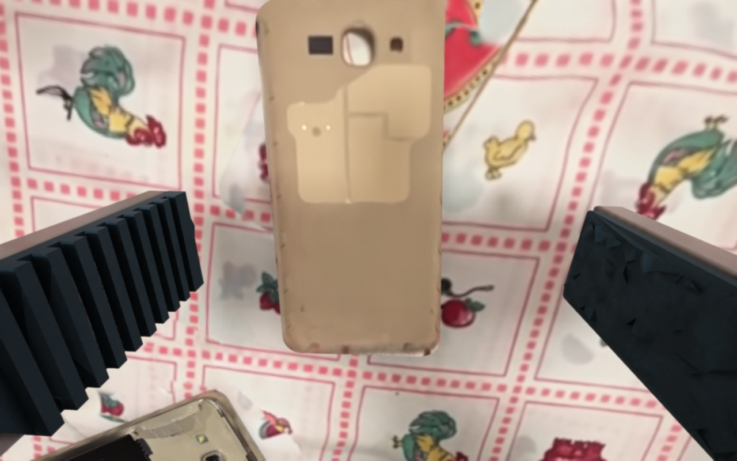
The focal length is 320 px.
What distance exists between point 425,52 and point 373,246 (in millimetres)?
85

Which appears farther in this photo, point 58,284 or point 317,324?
point 317,324

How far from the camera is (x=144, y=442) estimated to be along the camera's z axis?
169 mm

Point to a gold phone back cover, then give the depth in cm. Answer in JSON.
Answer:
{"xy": [377, 221], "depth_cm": 14.6}

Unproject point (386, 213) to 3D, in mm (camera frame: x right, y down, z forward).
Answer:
(8, -8, 145)

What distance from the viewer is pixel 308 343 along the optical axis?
159mm

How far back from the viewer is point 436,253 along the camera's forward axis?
145mm

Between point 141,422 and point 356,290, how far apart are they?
0.136 m

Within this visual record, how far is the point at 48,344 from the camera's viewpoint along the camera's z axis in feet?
0.141

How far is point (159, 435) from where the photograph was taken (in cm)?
16.7

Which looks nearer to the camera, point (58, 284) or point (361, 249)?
point (58, 284)

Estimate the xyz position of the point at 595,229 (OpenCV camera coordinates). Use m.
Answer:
(0.046, 0.000, 0.065)

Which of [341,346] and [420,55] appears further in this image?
[341,346]

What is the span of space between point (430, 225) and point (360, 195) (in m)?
0.035

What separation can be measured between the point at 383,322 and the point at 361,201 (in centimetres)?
6.1

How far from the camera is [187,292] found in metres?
0.074

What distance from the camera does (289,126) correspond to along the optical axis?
0.138 metres

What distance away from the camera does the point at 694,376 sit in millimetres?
44
